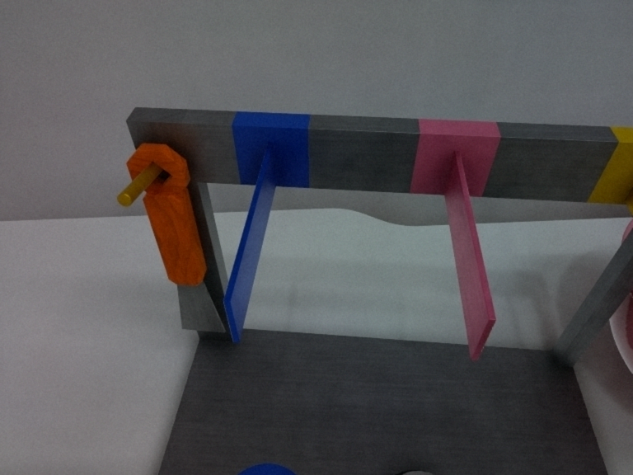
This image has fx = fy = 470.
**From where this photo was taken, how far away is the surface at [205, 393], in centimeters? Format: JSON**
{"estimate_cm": 25.4}

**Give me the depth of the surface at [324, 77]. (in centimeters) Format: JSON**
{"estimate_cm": 29.5}

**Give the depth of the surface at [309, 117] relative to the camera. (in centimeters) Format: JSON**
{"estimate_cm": 17.3}

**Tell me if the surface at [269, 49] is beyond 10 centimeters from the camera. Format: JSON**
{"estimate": true}

